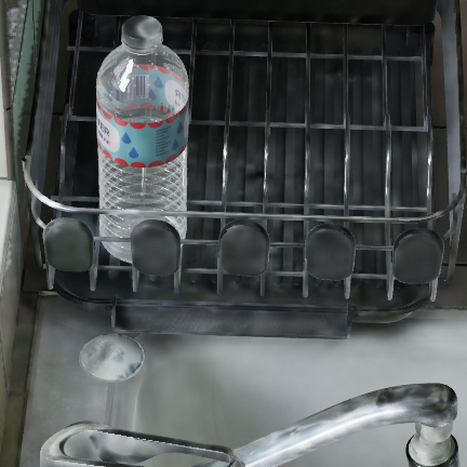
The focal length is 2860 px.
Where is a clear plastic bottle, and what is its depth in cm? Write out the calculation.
Pixel: (146, 88)
Opposite edges: (97, 127), (187, 127)
Size in the image = 187 - 97 = 90 px
True size ≈ 6.3 cm
Distance = focal length × true size / size in the image = 2860 × 6.3 / 90 = 200.2 cm
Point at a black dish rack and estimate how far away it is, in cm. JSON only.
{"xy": [321, 244], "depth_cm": 199.3}
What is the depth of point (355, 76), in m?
2.280
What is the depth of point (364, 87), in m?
2.272
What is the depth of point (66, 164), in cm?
218.5
